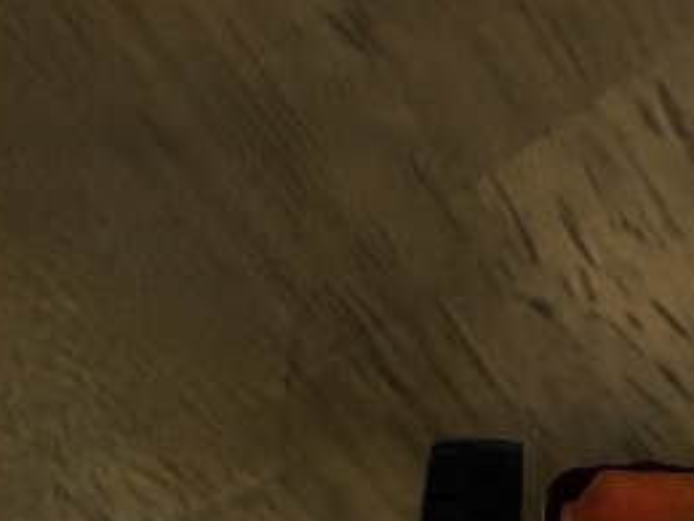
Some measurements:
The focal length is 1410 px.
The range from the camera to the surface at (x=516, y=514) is 14.6 cm.
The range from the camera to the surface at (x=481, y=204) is 18.8 cm.
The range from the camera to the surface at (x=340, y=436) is 19.4 cm.
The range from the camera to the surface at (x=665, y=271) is 18.9 cm.
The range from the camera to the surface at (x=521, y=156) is 18.7 cm.
